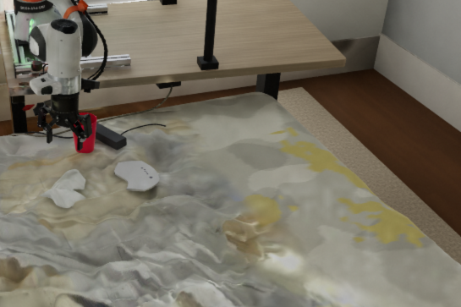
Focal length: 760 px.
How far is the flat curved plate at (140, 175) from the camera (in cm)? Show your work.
Physical span ≈ 11.9 cm
Opposite edges: (116, 175), (157, 175)
Apparent span = 157 - 116 = 41 px
Depth = focal length · physical span / apparent span = 760 · 11.9 / 41 = 220.6 cm
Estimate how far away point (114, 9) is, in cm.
296.5
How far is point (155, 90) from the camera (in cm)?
396.0
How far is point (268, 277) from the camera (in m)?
1.841
